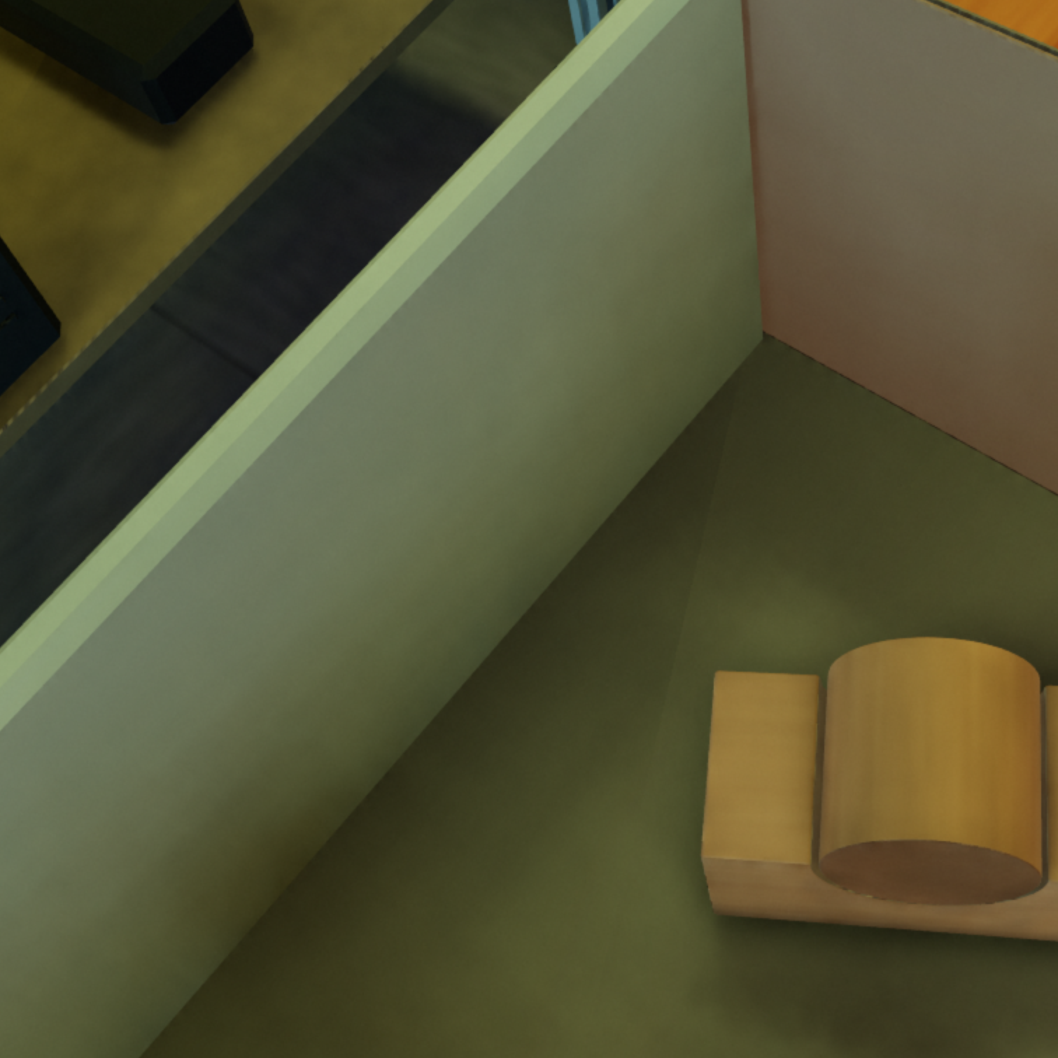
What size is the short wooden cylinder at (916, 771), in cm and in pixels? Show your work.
Physical span ≈ 2.8 cm
Opposite edges: (822, 771), (1040, 771)
Span in pixels = 1040 - 822 = 218 px
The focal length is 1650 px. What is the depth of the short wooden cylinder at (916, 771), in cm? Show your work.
Distance = focal length * physical span / span in pixels = 1650 * 2.8 / 218 = 21.2 cm
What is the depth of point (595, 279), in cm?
23.8
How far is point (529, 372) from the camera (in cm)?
23.8
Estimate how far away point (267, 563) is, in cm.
21.2
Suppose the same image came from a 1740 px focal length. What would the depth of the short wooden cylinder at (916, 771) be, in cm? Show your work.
Distance = focal length * physical span / span in pixels = 1740 * 2.8 / 218 = 22.3 cm
